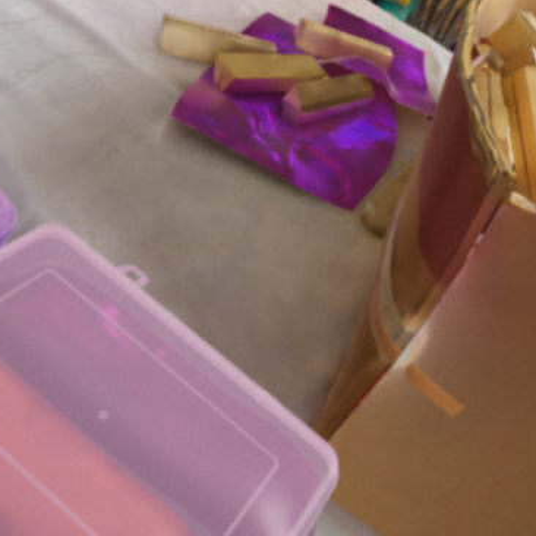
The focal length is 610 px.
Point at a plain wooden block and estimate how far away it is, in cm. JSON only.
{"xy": [191, 40], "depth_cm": 49.1}
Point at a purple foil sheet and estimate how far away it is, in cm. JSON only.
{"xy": [343, 175], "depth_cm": 47.2}
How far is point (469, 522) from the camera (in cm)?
26.8
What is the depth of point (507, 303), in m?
0.21
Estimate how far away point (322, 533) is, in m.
0.29
